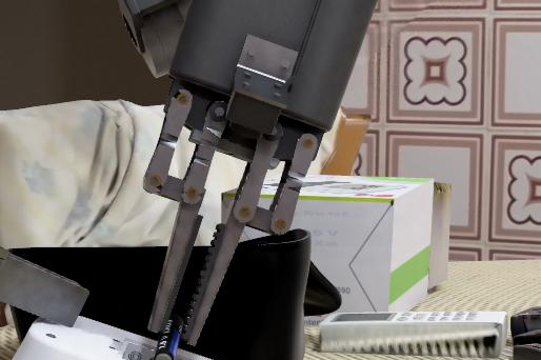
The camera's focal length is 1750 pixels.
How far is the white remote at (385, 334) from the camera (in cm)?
117.3
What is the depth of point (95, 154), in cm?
154.8
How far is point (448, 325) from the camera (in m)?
1.16
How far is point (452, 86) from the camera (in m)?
2.35
